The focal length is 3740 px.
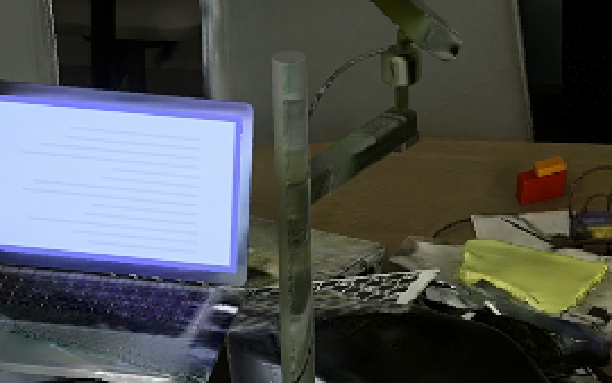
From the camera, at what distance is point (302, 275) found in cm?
355.1

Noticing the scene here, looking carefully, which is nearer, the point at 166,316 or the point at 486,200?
the point at 166,316

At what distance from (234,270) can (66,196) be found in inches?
8.48

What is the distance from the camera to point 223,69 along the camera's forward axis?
5027 mm

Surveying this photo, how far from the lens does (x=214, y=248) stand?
14.278ft

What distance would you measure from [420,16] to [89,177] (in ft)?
2.802

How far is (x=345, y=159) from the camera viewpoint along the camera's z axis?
357.5cm

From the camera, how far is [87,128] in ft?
14.262

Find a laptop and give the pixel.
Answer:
[85,171]

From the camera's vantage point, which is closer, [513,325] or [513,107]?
[513,325]

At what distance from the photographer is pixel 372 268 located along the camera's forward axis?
4536 millimetres

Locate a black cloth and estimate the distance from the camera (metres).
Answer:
(490, 377), 4.155 metres

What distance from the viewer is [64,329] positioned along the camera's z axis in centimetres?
426.8

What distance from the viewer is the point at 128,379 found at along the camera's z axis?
417.8cm

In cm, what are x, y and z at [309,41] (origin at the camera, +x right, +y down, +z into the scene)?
(0.5, -20.1, 503.1)

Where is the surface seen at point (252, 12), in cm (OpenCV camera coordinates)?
(-7.1, -24.0, 502.1)

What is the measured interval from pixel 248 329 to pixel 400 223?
579 mm

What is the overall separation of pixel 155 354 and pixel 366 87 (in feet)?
3.009
